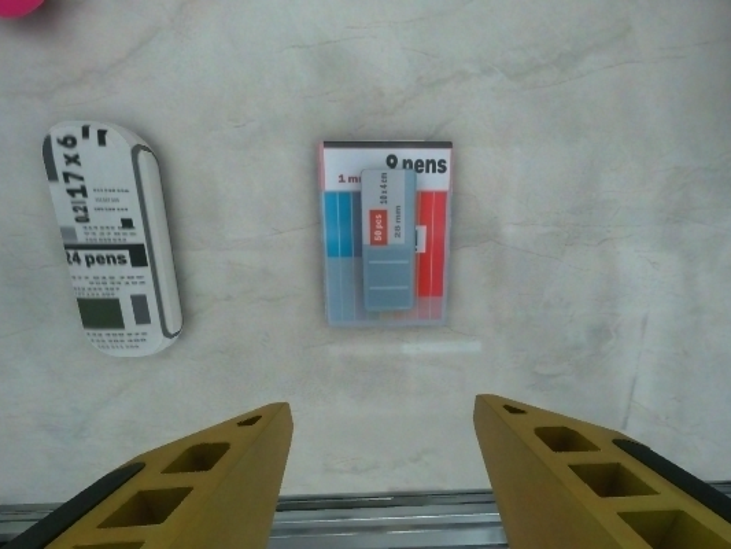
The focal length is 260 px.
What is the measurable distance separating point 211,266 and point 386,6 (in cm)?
22.9

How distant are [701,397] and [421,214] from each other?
0.321 meters

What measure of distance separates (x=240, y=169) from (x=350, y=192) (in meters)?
0.087

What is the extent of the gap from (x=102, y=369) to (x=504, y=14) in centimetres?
42.3

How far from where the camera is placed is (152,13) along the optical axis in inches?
7.44

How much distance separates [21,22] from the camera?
19.7cm

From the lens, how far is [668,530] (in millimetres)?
38

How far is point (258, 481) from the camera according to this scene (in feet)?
0.218

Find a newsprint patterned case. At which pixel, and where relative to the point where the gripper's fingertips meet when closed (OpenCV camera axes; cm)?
(118, 180), offset (-16.4, -10.8, 9.7)

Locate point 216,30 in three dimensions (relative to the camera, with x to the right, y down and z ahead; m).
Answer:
(-0.099, -0.166, 0.188)

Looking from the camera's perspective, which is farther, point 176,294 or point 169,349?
point 169,349

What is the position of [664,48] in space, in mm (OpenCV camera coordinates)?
(218, -162, 166)

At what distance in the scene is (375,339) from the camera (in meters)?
0.224

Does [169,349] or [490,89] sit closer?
[490,89]

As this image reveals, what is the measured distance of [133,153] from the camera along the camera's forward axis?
0.186 meters

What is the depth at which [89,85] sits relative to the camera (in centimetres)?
20.1

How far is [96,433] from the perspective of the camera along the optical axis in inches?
10.23
